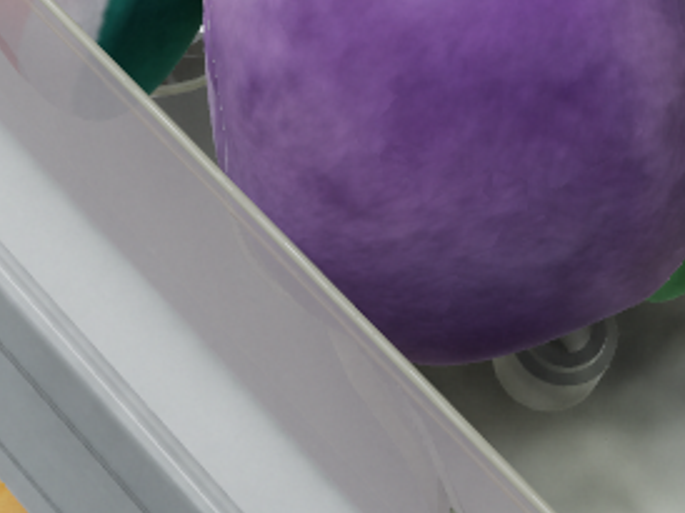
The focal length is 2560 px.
The vector from pixel (581, 371) to the purple toy located at (561, 8) has a length of 6.2 cm.
In camera coordinates, the purple toy located at (561, 8) has a depth of 29.5 cm.
Pixel (451, 178) sits 29.9 cm from the camera.
Checking pixel (273, 53) against pixel (103, 11), the farther from the camera turns out to be pixel (103, 11).
Pixel (581, 371) has a depth from the camera of 33.8 cm.
Measured point to point, pixel (478, 43) and pixel (273, 53) are 2.6 cm apart.
The estimated depth of pixel (296, 158) from the camera is 30.6 cm.
